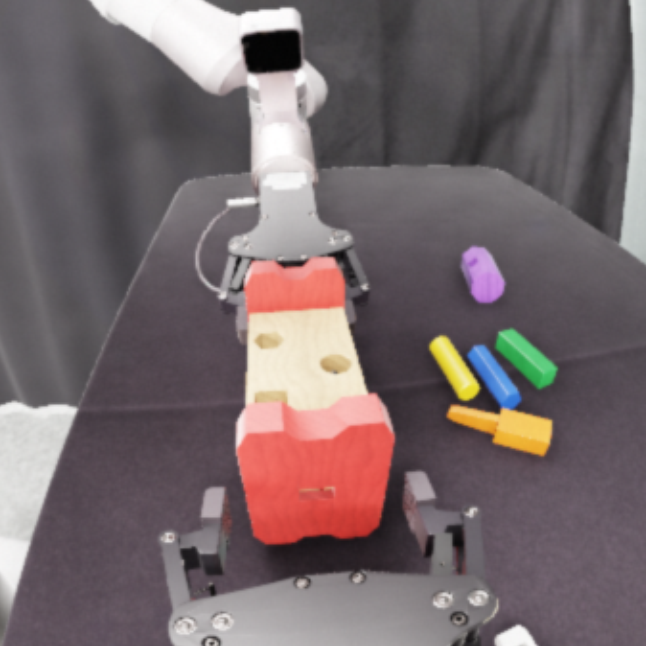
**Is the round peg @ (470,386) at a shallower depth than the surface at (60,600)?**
no

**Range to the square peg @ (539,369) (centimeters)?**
29.2 cm

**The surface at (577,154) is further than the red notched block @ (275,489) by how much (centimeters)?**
60.5 cm

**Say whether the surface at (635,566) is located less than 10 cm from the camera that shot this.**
no

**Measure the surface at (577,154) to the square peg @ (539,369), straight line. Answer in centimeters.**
72.0 cm

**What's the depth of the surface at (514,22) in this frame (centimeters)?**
73.7 cm

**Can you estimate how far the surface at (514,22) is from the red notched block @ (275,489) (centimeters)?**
97.5 cm

